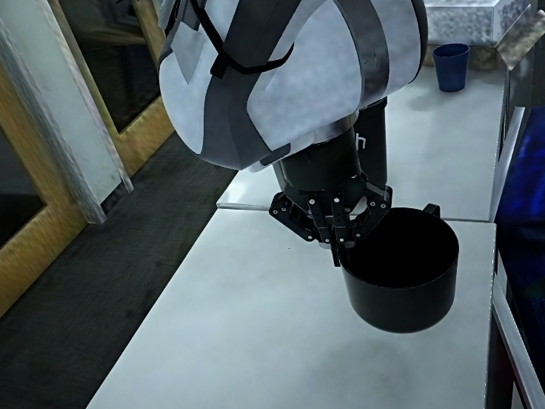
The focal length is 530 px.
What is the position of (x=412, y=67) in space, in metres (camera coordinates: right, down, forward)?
(0.092, -0.090, 0.350)

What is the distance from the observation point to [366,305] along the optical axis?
56.4 cm

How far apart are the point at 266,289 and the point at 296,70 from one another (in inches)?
19.49

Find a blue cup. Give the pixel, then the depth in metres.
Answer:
(446, 73), 1.074 metres

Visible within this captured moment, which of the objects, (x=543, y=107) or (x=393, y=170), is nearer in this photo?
(x=393, y=170)

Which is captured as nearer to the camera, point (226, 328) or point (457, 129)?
point (226, 328)

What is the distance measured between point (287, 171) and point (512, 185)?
58.6 cm

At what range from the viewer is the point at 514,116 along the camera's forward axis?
1.097 m

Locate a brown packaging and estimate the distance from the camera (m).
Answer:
(534, 27), 1.168 m

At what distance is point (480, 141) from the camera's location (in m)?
0.940

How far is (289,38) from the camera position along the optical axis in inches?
9.20

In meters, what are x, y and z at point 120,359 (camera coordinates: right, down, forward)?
(-0.206, 0.210, 0.718)

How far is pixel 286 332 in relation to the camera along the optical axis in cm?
69.4

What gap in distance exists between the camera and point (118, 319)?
7.591 feet

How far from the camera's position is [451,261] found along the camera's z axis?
1.941 feet

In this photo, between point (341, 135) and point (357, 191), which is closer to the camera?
point (341, 135)

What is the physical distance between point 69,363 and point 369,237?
190.6cm

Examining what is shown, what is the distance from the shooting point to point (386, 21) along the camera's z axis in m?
0.326

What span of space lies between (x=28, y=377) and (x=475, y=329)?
2.040 meters

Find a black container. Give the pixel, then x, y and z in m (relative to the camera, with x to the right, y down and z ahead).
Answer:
(415, 268), at (0.174, 0.078, 0.650)
